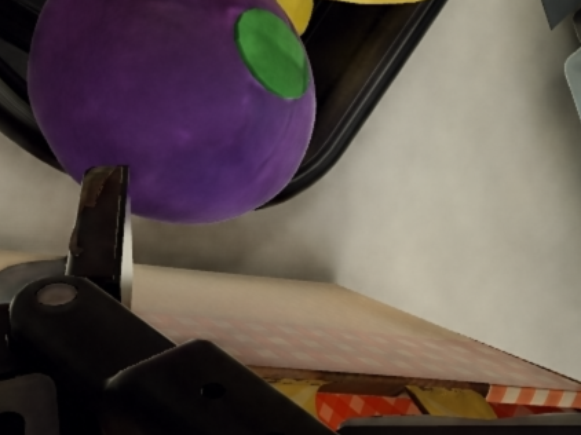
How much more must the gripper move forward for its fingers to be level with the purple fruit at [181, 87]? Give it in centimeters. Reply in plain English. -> The approach depth from the fingertips to the purple fruit at [181, 87] is about 3.7 cm.
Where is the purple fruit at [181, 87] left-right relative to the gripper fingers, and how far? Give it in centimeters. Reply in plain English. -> The left/right displacement of the purple fruit at [181, 87] relative to the tool tip is 3.0 cm left.
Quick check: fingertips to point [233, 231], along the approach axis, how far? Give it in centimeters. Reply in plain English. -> The fingertips would draw even with point [233, 231] after a forward move of 13.4 cm.
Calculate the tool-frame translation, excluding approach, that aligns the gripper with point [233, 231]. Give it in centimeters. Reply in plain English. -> The sideways and vertical offset from the gripper's axis to point [233, 231] is 0.9 cm left and 8.3 cm down.
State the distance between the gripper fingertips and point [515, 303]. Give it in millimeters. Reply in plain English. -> The separation between the fingertips and point [515, 303] measures 257 mm.
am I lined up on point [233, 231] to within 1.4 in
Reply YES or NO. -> NO.
